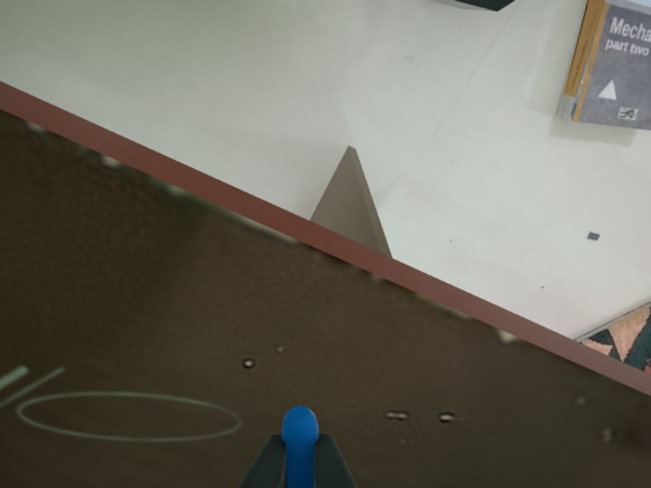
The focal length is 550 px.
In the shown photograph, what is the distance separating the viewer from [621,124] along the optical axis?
1157mm

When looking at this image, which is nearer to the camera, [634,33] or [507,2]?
[507,2]

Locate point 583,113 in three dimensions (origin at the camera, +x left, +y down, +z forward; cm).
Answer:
(-53.8, -27.3, 114.5)

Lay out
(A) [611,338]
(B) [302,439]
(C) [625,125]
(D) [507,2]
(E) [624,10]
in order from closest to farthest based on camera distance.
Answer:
1. (B) [302,439]
2. (D) [507,2]
3. (E) [624,10]
4. (C) [625,125]
5. (A) [611,338]

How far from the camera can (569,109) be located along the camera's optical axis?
115.5 centimetres

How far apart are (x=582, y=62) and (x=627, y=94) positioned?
119 millimetres

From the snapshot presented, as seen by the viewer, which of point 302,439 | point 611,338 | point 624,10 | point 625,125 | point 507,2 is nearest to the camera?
point 302,439

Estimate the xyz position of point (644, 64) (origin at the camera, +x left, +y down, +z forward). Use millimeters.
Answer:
(-644, -363, 1108)

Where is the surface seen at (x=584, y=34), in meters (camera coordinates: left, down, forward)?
(-0.522, -0.422, 1.105)

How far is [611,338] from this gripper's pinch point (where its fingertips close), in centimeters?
152.2

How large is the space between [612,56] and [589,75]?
0.054m

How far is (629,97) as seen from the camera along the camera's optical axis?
113.4cm

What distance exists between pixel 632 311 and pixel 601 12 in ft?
2.445

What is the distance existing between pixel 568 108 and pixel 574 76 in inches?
2.59

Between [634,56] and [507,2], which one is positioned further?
[634,56]

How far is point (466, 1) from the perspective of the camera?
851mm

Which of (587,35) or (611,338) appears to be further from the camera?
(611,338)

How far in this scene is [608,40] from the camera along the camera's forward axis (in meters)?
1.087

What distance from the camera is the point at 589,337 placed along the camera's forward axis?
1.414 m

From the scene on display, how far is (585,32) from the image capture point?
1.103 meters

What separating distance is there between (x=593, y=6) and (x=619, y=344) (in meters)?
0.842

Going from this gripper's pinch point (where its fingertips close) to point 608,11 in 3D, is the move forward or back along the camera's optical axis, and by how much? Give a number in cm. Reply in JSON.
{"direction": "forward", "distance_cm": 95.9}

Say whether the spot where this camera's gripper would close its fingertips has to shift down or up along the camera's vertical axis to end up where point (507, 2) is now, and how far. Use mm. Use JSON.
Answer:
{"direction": "up", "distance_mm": 418}

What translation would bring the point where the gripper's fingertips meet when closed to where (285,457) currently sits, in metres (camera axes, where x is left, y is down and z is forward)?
(0.002, -0.004, -0.009)

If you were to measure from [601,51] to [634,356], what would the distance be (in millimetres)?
808

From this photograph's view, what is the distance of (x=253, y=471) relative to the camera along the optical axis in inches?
3.43

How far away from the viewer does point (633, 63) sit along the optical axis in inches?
43.58
